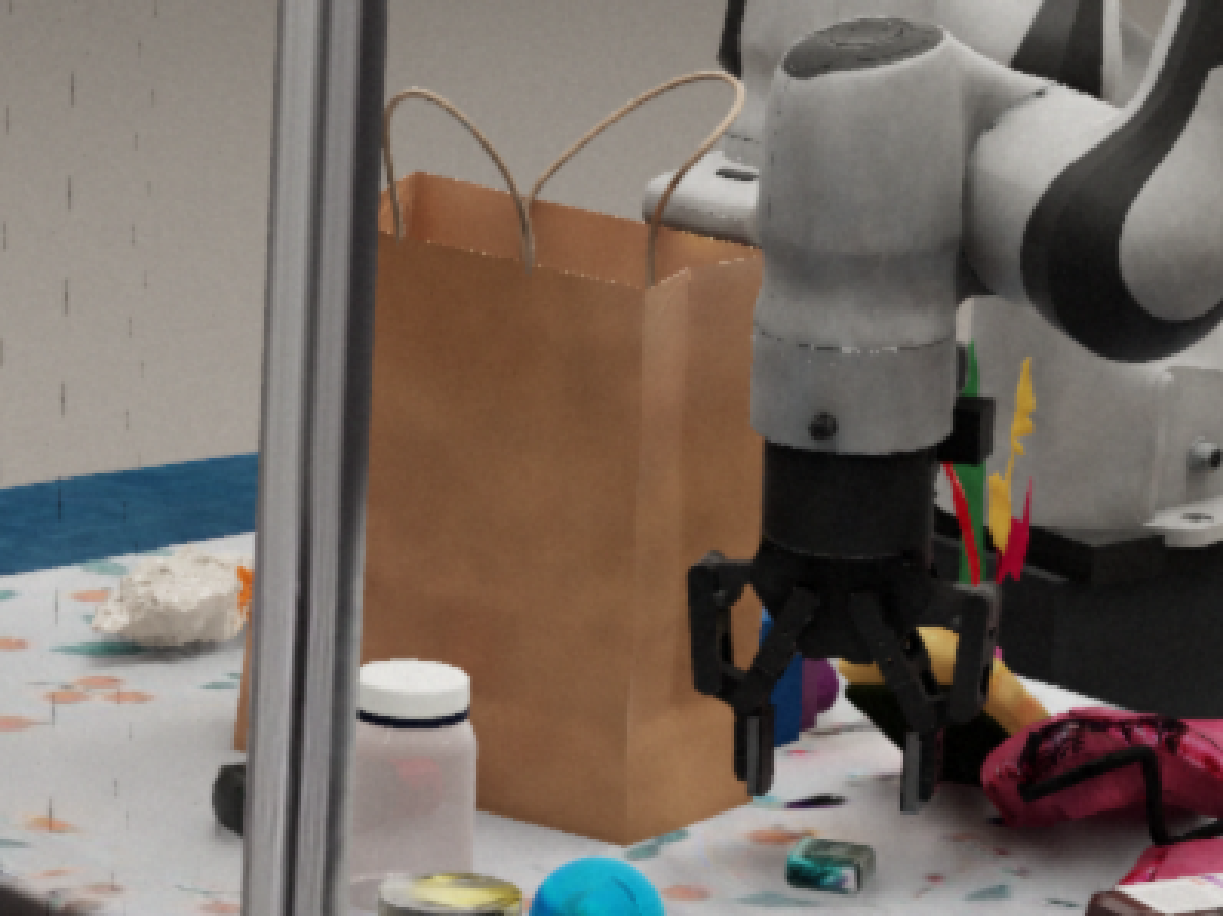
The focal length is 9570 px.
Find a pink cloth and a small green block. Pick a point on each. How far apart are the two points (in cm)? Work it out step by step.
Pink cloth: pixel (1215, 766), depth ≈ 428.3 cm
Small green block: pixel (815, 874), depth ≈ 419.8 cm
Offset across the image ≈ 18.6 cm
Depth offset = 428.3 - 419.8 = 8.5 cm
Total distance = sqrt(offset across the image^2 + depth offset^2) = sqrt(18.6^2 + 8.5^2) = 20.5 cm
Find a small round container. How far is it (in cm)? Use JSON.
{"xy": [407, 905], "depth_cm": 407.1}
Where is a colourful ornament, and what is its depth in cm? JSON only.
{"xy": [1009, 557], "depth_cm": 442.0}
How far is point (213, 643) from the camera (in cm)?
454.9
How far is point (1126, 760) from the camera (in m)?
4.204
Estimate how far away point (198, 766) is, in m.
4.349
